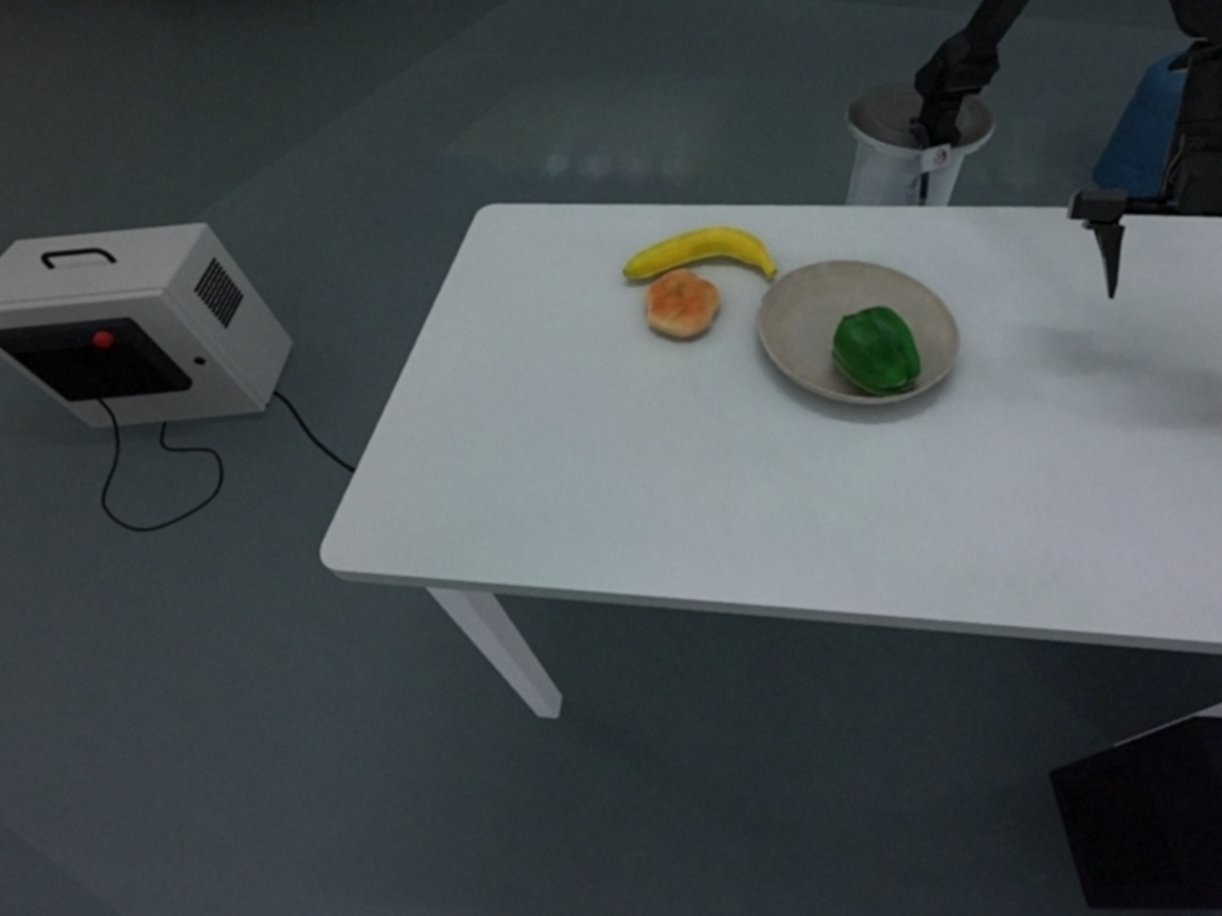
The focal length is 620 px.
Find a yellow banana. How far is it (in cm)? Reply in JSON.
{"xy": [666, 252], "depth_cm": 78.7}
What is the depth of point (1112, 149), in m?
2.04
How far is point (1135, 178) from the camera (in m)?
2.00
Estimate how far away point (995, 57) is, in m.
0.86
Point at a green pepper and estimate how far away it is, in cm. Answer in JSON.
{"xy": [871, 362], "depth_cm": 61.8}
